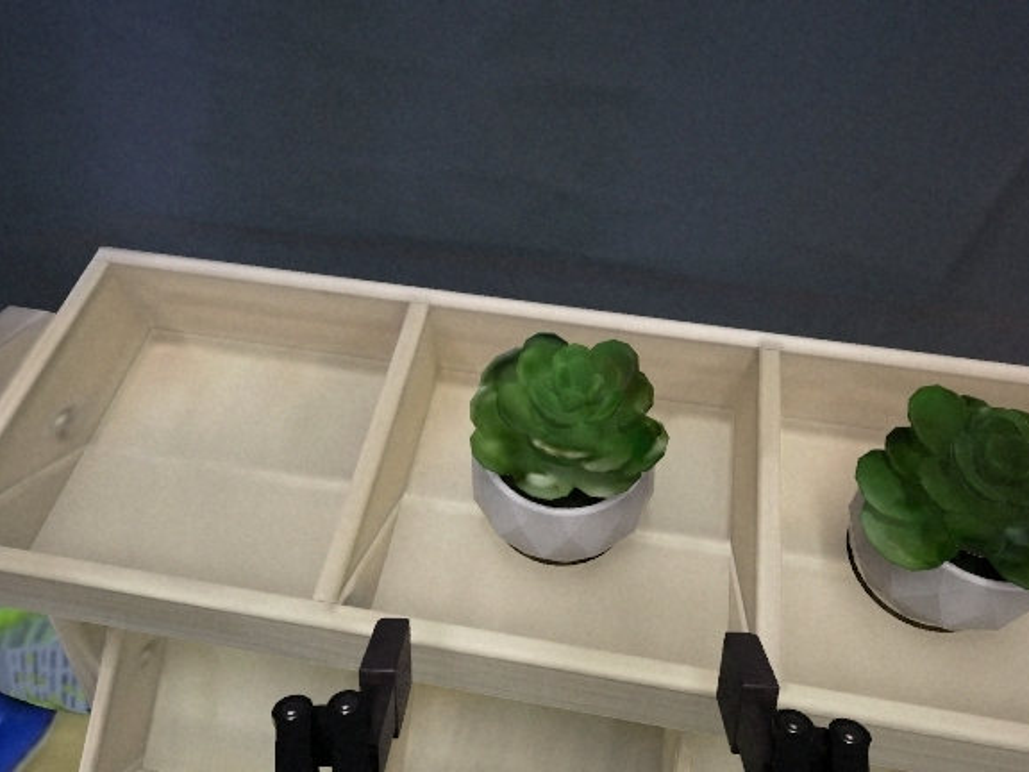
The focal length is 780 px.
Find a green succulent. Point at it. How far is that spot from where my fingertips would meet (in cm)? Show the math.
Where the fingertips would meet: at (565, 661), depth ≈ 17.6 cm
Green succulent: at (995, 540), depth ≈ 21.8 cm
Forward = object depth - fingertip depth = 21.8 - 17.6 = 4.2 cm
Right of the fingertips ≈ 12.2 cm
Down from the fingertips ≈ -1.9 cm
Straight-line distance = √(forward² + right² + down²) = √(4.2² + 12.2² + (-1.9)²) = 13.0 cm
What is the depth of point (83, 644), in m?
0.347
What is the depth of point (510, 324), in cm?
29.8
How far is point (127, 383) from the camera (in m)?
0.328
